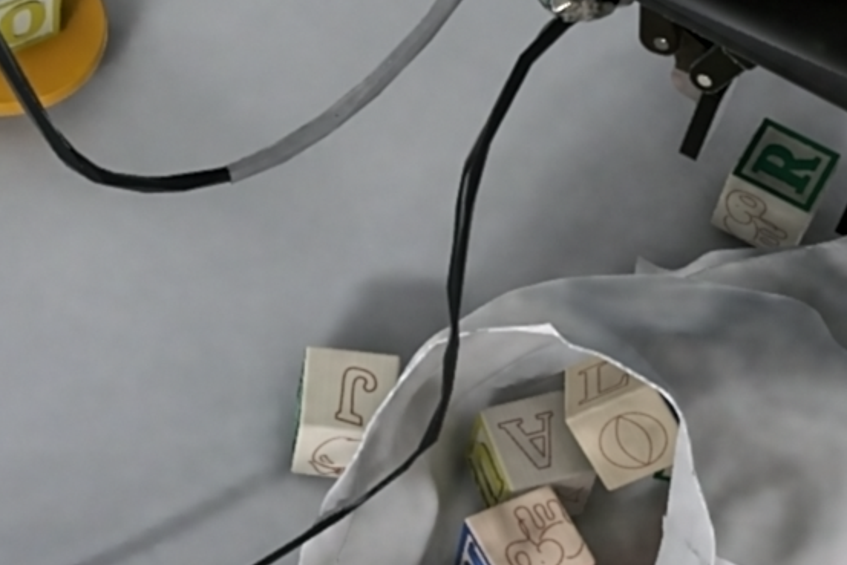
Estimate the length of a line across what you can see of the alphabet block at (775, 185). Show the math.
Physical size ≈ 4.1 cm
Endpoints: (748, 241), (802, 134)
Size in pixels = √((802 − 748)² + (241 − 134)²) = 120 px
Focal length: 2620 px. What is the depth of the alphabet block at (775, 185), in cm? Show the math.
Distance = focal length × physical size ÷ size in pixels = 2620 × 4.1 ÷ 120 = 89.5 cm
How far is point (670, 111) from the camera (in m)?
0.94
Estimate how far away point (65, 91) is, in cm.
88.5
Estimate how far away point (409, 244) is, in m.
0.89
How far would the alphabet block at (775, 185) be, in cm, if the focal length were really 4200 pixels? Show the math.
Distance = focal length × physical size ÷ size in pixels = 4200 × 4.1 ÷ 120 = 143.5 cm
